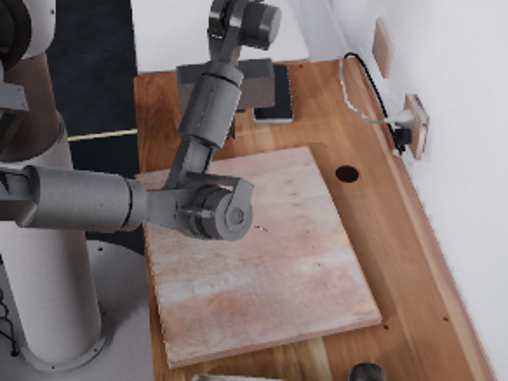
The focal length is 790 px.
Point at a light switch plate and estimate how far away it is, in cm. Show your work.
Pixel: (381, 47)
Opposite edges: (383, 19), (383, 77)
Span in the image = 77 - 19 = 58 px
Real span ≈ 11.5 cm
Depth = focal length · real span / span in the image = 790 · 11.5 / 58 = 156.6 cm
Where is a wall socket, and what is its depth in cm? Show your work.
Pixel: (418, 147)
Opposite edges: (414, 94), (420, 158)
Span in the image = √((420 - 414)² + (158 - 94)²) = 64 px
Real span ≈ 11.4 cm
Depth = focal length · real span / span in the image = 790 · 11.4 / 64 = 140.7 cm
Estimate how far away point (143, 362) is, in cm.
167.4
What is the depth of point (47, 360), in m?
1.66
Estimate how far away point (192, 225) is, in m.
1.06
